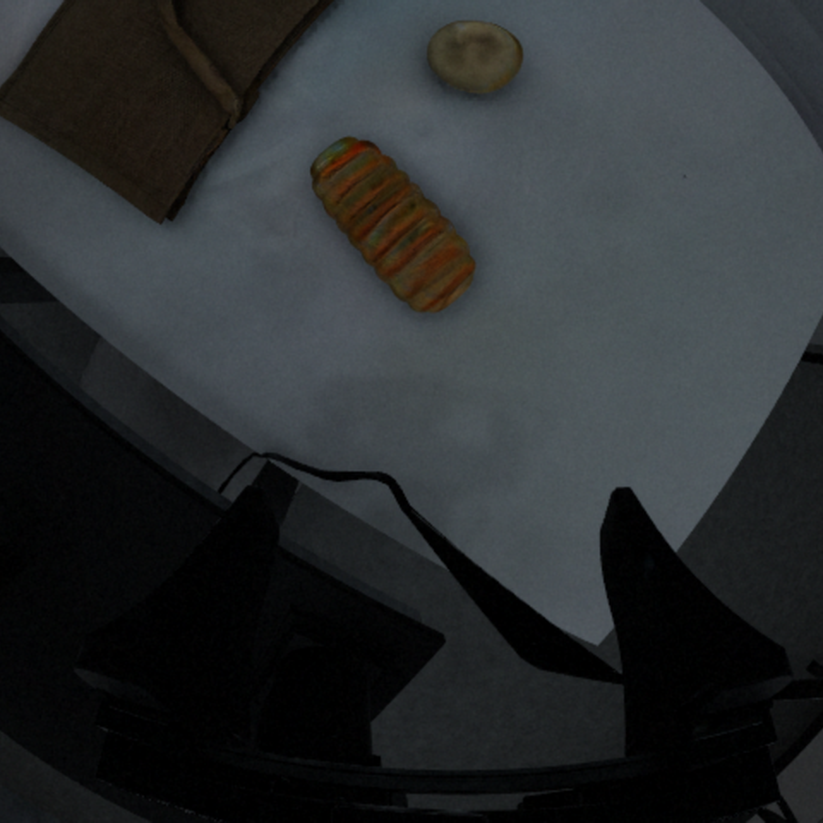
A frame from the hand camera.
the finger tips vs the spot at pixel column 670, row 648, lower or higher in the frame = Higher
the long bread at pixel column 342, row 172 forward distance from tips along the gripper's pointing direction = 24.8 cm
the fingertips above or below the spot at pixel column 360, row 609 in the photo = Above
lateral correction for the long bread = Left: 7.5 cm
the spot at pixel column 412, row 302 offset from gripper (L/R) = Left: 2.7 cm
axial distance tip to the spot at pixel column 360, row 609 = 7.6 cm
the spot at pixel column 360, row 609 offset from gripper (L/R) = Left: 6.5 cm
